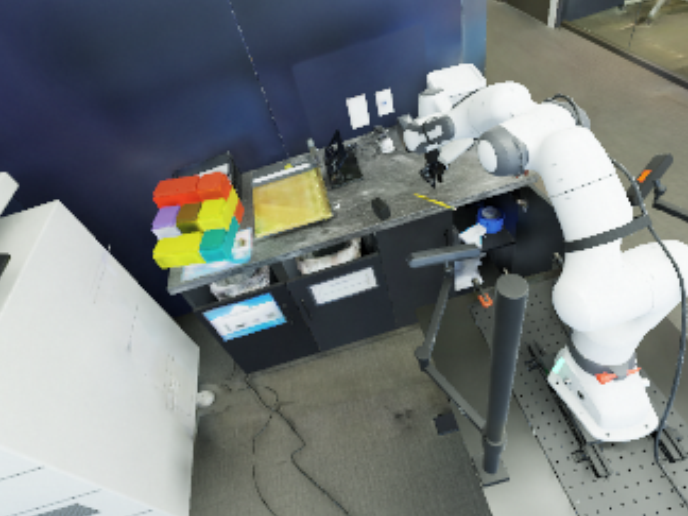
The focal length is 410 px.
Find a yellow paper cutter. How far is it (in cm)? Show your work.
Position in the image: (296, 179)
Endpoints: (252, 199), (322, 177)
Apparent size = sqrt((322 - 252)^2 + (199 - 177)^2) = 73 px
Actual size ≈ 30.8 cm
Depth = focal length * actual size / apparent size = 410 * 30.8 / 73 = 173.0 cm
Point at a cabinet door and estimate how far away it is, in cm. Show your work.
Position in the image: (268, 317)
Endpoints: (218, 342), (301, 316)
Apparent size = sqrt((301 - 218)^2 + (342 - 316)^2) = 87 px
Actual size ≈ 39.4 cm
Depth = focal length * actual size / apparent size = 410 * 39.4 / 87 = 185.7 cm
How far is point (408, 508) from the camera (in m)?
1.593
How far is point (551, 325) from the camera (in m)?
1.101
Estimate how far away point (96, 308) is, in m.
1.543
